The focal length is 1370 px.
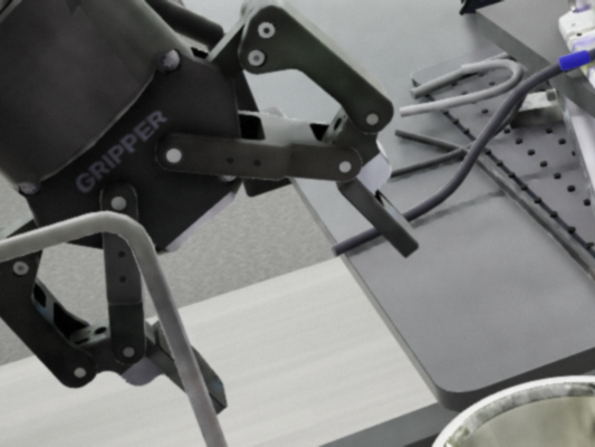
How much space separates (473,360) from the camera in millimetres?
828

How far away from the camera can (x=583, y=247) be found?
91.1cm

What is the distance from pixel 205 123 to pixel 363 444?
168.6 cm

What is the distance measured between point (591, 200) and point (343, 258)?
18.4 cm

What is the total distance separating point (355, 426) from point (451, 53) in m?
1.077

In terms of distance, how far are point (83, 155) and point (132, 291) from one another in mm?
50

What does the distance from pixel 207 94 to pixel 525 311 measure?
1.502 feet

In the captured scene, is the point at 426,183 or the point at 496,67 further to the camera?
the point at 496,67

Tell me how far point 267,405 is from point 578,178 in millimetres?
1446

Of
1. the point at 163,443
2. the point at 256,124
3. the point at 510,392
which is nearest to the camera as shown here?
the point at 256,124

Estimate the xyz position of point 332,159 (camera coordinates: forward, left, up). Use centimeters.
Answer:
(46.1, -1.2, 2.2)

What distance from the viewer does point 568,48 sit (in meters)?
1.033

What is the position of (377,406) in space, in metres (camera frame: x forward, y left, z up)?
(2.284, -0.134, -0.304)

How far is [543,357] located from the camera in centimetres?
81.2

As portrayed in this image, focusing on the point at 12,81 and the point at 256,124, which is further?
the point at 256,124

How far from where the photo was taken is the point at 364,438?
6.902ft

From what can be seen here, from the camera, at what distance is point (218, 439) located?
0.742ft

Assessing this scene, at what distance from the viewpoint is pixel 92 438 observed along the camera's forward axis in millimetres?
2410

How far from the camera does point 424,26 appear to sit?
1.379 m

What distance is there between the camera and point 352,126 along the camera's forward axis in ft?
1.518

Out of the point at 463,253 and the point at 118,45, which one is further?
the point at 463,253

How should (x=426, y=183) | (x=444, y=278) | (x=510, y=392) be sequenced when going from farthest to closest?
1. (x=426, y=183)
2. (x=444, y=278)
3. (x=510, y=392)

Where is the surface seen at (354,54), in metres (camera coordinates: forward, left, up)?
(1.358, -0.056, 0.167)
